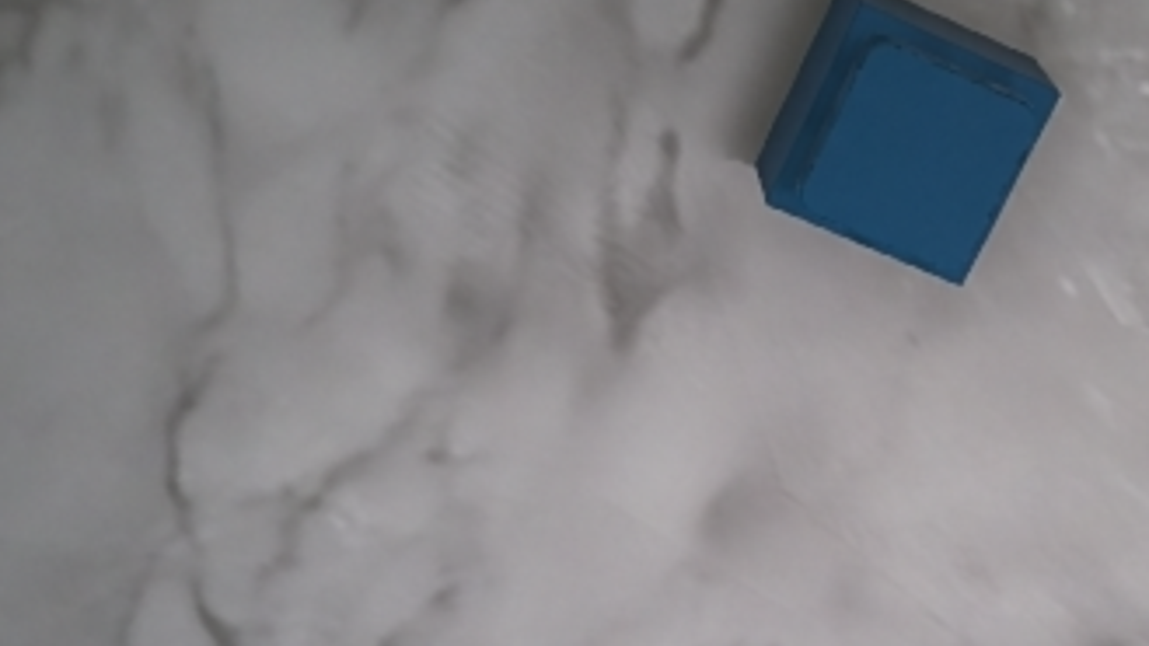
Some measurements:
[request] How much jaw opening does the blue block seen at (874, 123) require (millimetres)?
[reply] About 36 millimetres.
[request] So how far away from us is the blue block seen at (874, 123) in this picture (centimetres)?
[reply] About 33.2 centimetres.
